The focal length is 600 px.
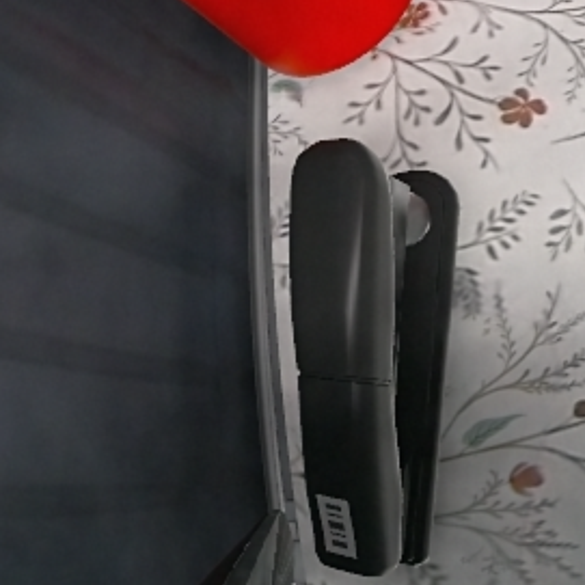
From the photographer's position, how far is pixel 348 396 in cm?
18.1

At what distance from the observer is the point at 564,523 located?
7.22 inches

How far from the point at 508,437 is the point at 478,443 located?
0.012 meters

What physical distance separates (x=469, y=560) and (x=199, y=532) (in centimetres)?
13.0

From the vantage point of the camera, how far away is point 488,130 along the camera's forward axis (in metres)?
0.224

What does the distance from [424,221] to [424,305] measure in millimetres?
32

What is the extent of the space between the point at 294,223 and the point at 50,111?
0.132 meters

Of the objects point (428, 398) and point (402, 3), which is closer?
point (428, 398)

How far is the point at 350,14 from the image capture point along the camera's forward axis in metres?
0.240

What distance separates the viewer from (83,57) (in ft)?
0.845

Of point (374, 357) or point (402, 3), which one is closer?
point (374, 357)

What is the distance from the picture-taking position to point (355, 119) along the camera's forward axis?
263 mm

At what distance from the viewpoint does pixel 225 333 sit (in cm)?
32.5

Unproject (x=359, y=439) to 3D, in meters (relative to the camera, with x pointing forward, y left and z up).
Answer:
(0.182, -0.019, -0.046)

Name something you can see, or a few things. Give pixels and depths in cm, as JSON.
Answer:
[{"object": "black stapler", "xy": [381, 495], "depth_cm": 18.7}]

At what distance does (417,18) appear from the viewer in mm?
254

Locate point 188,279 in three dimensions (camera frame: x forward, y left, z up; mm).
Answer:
(306, 53, 6)
